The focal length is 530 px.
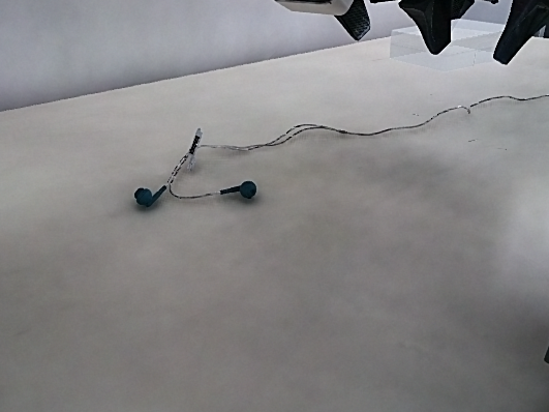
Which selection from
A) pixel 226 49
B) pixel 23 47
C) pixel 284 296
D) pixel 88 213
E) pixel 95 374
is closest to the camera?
pixel 95 374

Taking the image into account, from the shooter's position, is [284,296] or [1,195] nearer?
[284,296]

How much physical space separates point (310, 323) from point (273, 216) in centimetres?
13.7

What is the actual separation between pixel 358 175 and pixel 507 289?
0.641 ft

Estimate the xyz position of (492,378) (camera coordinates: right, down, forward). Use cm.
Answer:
(11.4, 9.1, 29.4)

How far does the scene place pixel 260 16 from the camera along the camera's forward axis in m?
0.960

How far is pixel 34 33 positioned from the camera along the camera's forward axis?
2.255 ft

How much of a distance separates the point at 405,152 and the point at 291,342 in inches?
13.21

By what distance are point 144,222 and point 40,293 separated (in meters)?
0.112

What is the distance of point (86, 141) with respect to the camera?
1.950 ft

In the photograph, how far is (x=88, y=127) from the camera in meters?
0.637

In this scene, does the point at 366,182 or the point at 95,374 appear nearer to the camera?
the point at 95,374

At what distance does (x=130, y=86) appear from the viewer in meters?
0.819

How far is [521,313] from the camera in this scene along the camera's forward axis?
34.6 centimetres

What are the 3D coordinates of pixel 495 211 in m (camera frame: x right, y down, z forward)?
(0.185, 0.005, 0.469)

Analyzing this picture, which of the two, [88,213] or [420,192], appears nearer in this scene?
[88,213]

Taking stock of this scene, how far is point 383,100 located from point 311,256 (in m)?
0.436

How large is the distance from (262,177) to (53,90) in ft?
1.315

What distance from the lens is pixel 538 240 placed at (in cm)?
42.7

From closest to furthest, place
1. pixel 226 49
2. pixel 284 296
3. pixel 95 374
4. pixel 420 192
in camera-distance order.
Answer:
pixel 95 374 < pixel 284 296 < pixel 420 192 < pixel 226 49

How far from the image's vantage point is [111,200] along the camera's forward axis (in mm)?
462

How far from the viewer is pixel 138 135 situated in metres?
0.617

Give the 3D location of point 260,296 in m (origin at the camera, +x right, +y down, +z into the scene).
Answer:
(-0.011, 0.059, 0.347)
